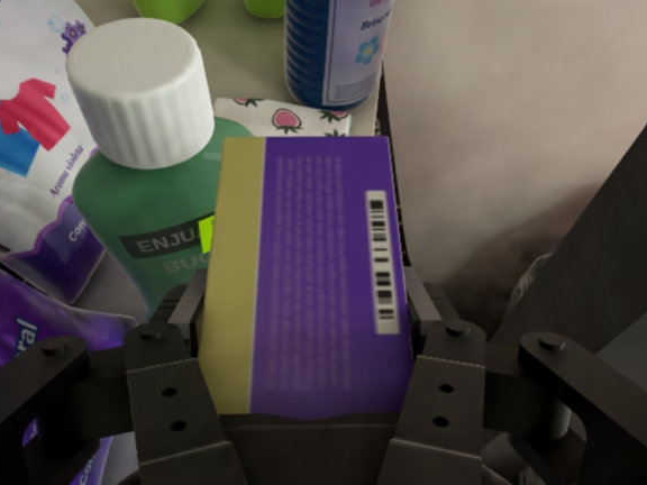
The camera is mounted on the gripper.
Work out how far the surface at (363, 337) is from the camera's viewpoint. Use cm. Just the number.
12.8
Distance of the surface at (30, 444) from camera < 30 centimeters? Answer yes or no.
yes
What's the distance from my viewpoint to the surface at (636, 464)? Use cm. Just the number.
8.6
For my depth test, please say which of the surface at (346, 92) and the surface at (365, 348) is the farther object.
surface at (346, 92)
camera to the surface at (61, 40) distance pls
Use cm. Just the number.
30.6
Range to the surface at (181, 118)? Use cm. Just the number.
17.6
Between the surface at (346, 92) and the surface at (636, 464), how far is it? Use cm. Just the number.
34.0
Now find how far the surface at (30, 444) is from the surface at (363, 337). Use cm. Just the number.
7.4
